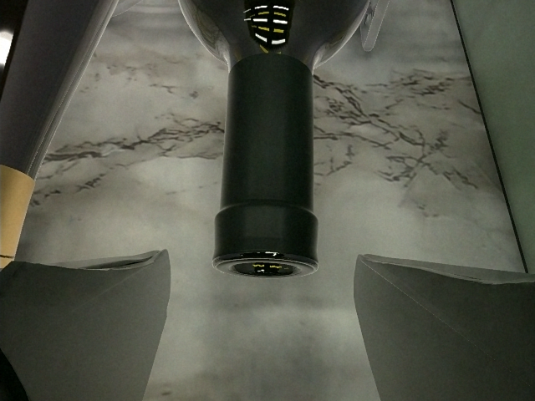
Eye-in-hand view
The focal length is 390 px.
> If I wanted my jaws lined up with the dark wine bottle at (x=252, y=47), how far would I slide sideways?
left by 0.3 centimetres
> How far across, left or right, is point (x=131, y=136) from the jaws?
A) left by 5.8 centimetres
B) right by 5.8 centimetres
A
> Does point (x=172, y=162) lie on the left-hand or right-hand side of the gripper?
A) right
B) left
B
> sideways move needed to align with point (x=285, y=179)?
right by 0.6 centimetres
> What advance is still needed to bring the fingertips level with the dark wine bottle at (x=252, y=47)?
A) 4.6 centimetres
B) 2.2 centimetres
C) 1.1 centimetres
A
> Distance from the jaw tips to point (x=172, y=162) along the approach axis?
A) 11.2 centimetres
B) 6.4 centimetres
B
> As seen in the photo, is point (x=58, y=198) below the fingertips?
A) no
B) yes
A
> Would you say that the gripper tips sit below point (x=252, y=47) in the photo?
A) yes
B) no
A
